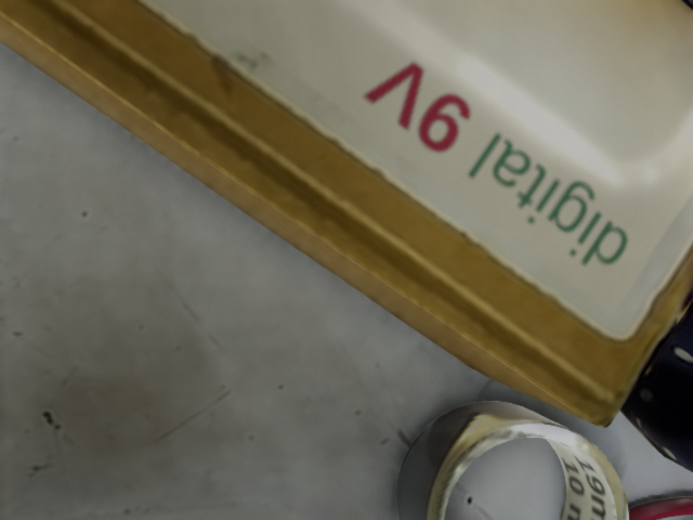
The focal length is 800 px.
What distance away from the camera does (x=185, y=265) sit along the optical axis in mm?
169

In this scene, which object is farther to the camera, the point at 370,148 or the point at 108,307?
the point at 108,307

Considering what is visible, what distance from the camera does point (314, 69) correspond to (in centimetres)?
11.6

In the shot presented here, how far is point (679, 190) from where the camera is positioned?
5.04 inches

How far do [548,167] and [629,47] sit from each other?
0.023 m

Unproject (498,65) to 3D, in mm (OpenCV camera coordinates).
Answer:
(23, -29, 121)

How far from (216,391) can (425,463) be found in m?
0.047

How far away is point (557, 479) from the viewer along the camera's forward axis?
18.9 cm

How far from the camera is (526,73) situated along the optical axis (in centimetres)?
12.2

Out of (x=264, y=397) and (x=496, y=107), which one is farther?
(x=264, y=397)

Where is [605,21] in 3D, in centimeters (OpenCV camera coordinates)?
(4.0, -3.7, 12.4)

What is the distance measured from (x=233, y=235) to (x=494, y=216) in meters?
0.067

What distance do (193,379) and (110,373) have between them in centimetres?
1.7

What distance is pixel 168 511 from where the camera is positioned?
170 mm

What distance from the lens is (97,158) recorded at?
0.538 feet

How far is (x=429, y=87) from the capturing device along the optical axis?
0.119 meters

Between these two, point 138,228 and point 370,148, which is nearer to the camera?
point 370,148

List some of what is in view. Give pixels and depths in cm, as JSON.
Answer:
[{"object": "tape roll", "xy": [433, 479], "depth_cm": 16.4}]
